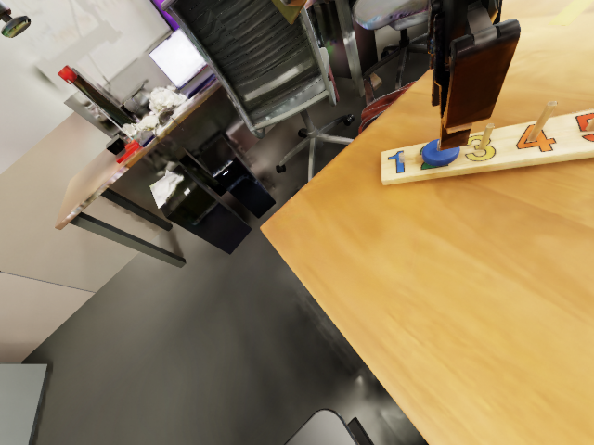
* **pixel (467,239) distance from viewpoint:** 21 cm
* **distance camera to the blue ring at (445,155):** 25 cm
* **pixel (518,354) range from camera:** 16 cm
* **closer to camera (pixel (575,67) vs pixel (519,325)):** Pixel (519,325)
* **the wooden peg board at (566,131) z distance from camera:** 21 cm
